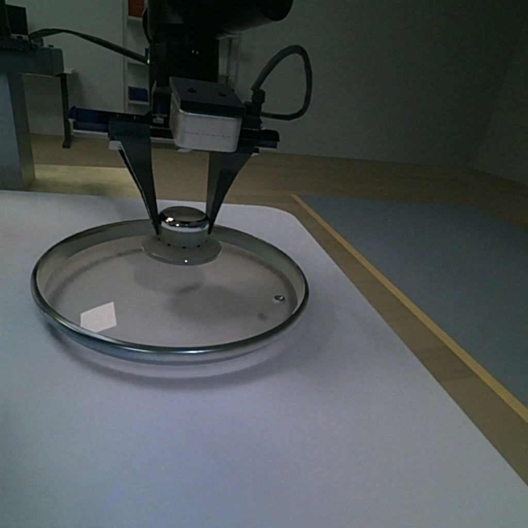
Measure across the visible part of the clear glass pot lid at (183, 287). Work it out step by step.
Actual span ≈ 22.0 cm
Edges: (50, 323), (291, 258)
Apparent span = √((291 − 50)² + (323 − 258)²) = 250 px
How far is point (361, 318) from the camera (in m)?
0.381
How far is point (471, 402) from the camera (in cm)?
140.1
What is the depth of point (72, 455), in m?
0.213
